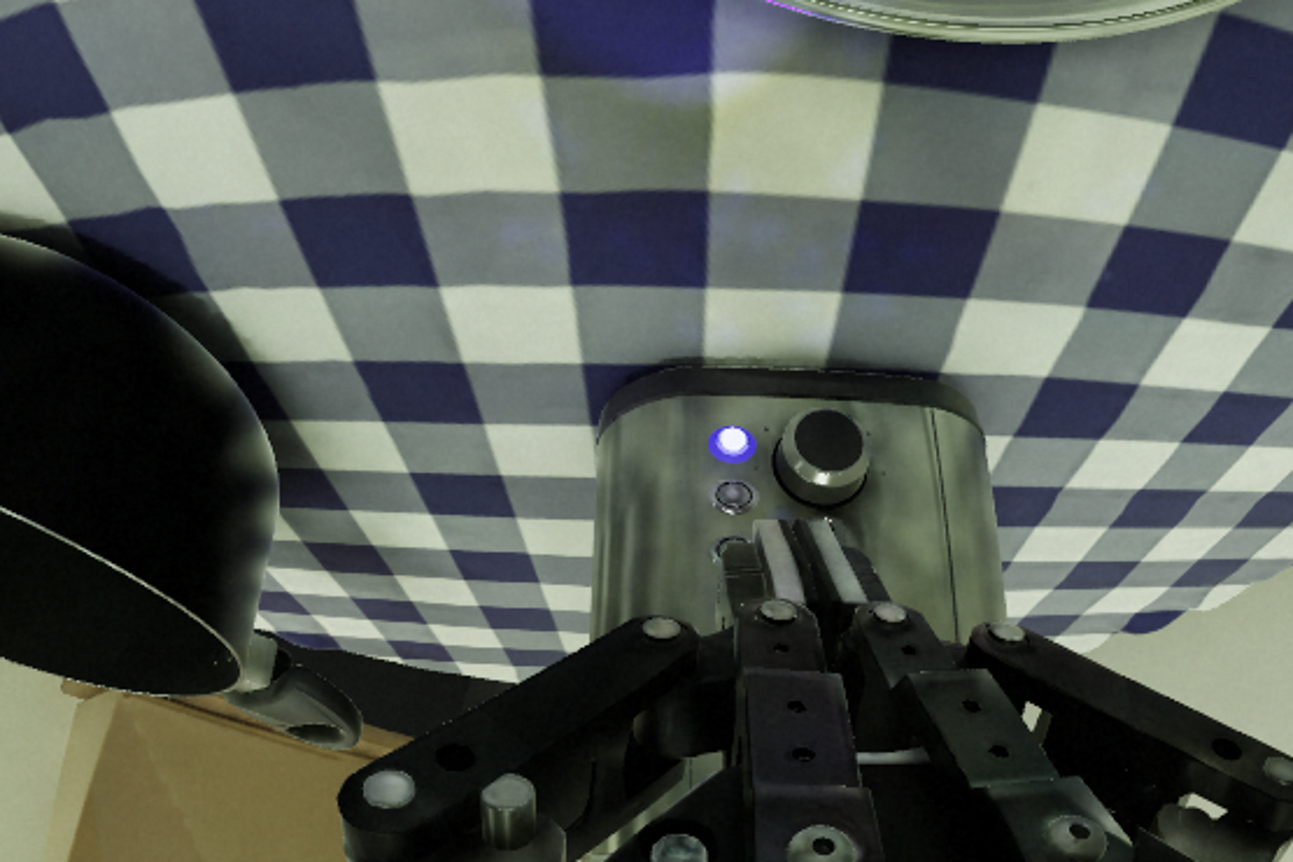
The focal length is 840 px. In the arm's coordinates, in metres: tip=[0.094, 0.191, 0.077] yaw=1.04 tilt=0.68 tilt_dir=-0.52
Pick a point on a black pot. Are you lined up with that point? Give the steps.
Black pot: at (5, 383)
Going straight down, the gripper lands at: (758, 195)
Gap right in the picture ≈ -0.217 m
Gap up in the picture ≈ -0.006 m
Picture right, in the arm's axes = (cos(yaw), sin(yaw)) = (cos(1.04), sin(1.04)) = (0.506, 0.862)
Picture up, in the arm's axes = (-sin(yaw), cos(yaw)) = (-0.862, 0.506)
Move = gap right × picture right + gap up × picture up = -0.217 × (0.506, 0.862) + (-0.006) × (-0.862, 0.506) = (-0.105, -0.190) m
Target = tip + move = (0.094, 0.191) + (-0.105, -0.190) = (-0.011, 0.001) m
Length of the move = √((-0.105)² + (-0.190)²) = 0.217 m
Lined up (within 0.02 m)? 0.217 ≥ 0.02, so no
